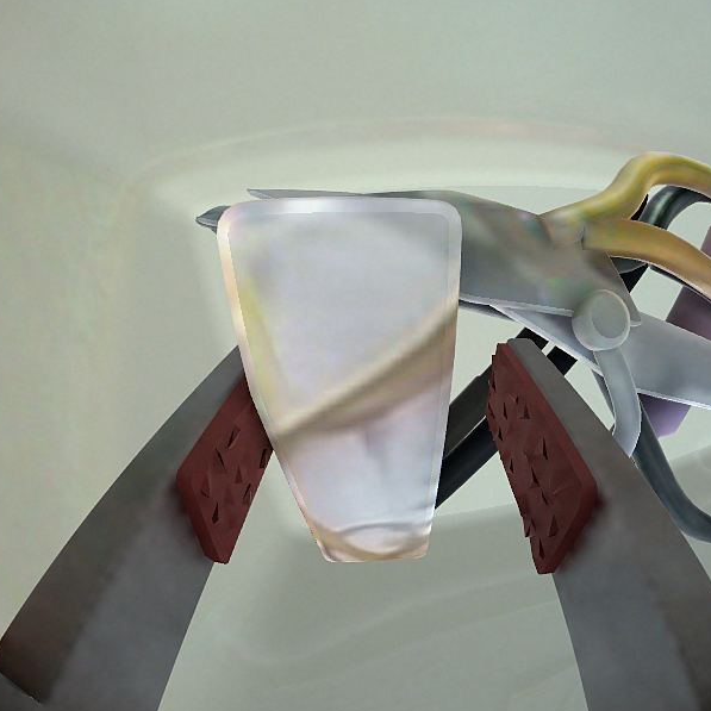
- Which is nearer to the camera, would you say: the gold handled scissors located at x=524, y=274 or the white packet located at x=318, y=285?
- It's the white packet.
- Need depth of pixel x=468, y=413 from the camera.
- Close to 10.5 cm.
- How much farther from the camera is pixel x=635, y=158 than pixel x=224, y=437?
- Looks like 3.2 cm.
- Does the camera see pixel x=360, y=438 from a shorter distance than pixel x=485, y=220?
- Yes.
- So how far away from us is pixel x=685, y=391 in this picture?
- It's roughly 7.4 cm from the lens.
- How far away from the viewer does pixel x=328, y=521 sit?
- The depth is 8.0 cm.
